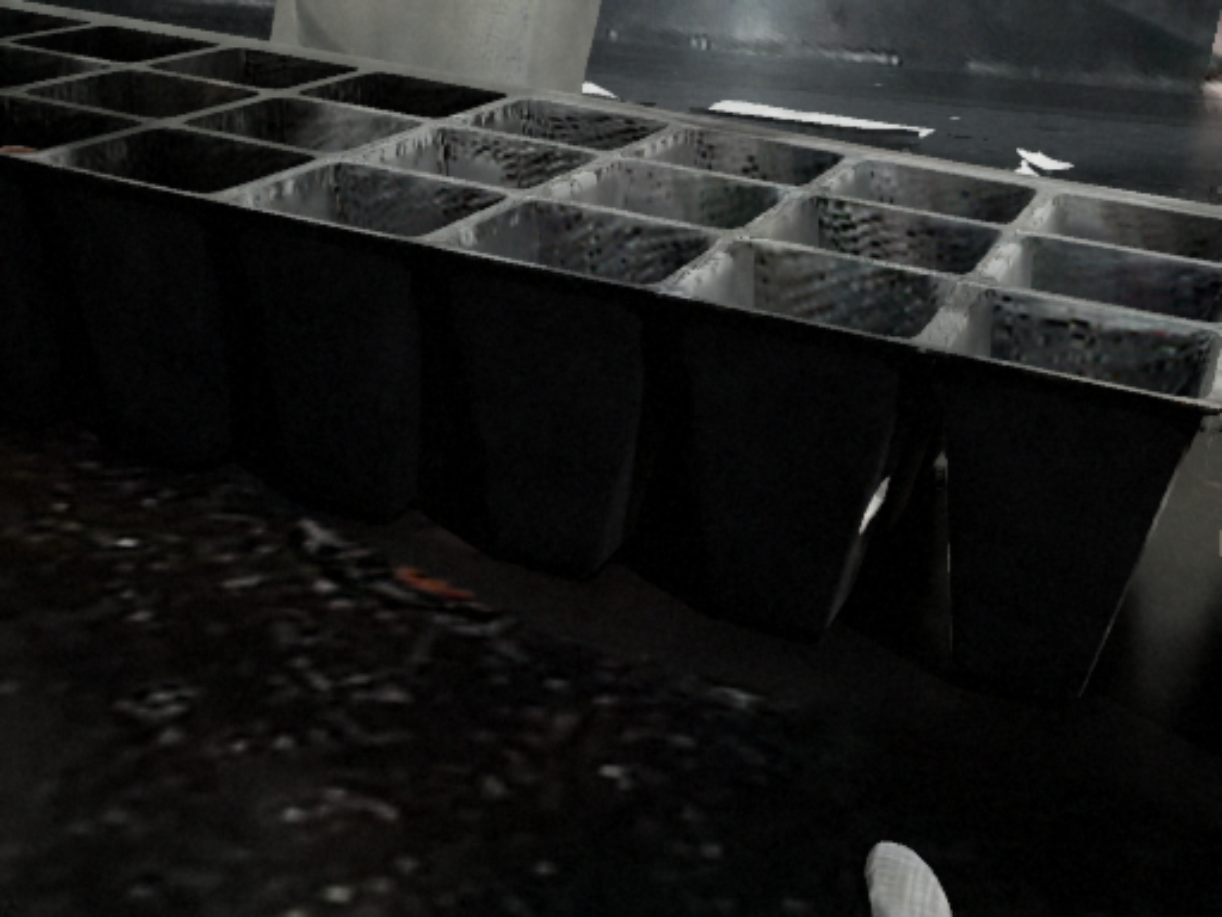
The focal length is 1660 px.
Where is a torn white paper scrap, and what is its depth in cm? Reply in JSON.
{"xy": [736, 108], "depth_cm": 44.0}
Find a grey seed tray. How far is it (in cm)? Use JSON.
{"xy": [452, 206], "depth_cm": 20.4}
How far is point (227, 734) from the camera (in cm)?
16.0
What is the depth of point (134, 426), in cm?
21.2
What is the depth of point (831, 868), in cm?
14.8
